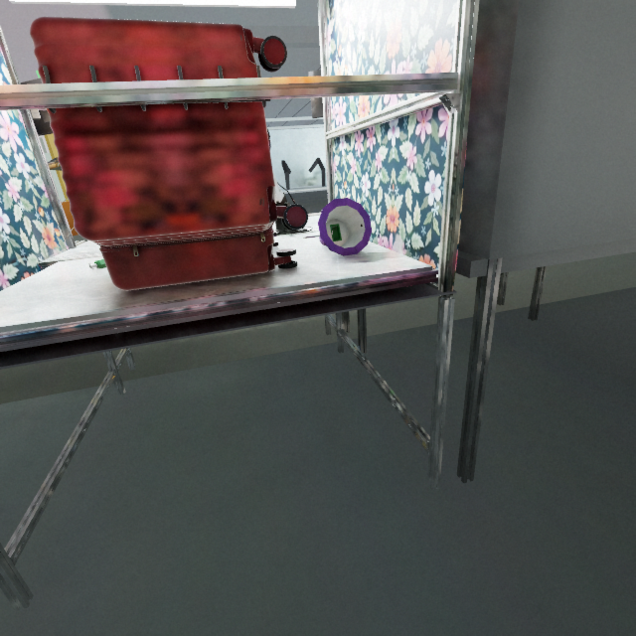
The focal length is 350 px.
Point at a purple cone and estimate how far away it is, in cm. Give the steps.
Location: (342, 217)
Edges: (340, 198), (348, 255)
Size in pixels = √((348 - 340)² + (255 - 198)²) = 58 px
Physical size ≈ 16.8 cm
Depth = focal length · physical size / size in pixels = 350 · 16.8 / 58 = 101.4 cm
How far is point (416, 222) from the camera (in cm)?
104.5
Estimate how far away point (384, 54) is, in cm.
107.5
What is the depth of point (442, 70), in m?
0.812
